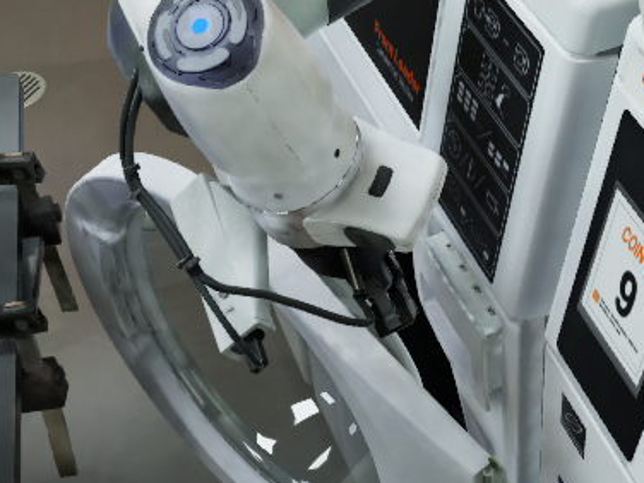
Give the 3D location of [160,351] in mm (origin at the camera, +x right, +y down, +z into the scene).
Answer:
(-183, 125, 1500)

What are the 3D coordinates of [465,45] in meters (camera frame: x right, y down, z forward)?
(0.098, -0.134, 0.927)

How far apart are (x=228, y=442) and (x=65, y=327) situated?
797 mm

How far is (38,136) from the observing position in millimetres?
2605

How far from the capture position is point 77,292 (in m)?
2.28

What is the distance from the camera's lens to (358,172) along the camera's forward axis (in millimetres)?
823

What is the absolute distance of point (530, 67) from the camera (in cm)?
84.3

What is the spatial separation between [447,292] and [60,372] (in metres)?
0.38

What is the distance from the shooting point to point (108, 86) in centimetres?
269.7

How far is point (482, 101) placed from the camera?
91.5 centimetres

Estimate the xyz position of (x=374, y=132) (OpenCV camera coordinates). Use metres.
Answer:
(0.032, -0.067, 0.836)

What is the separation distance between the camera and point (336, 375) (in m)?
1.13

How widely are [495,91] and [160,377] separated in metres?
0.73

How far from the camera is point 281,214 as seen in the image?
0.82 m

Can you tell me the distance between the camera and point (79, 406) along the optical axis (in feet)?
6.87
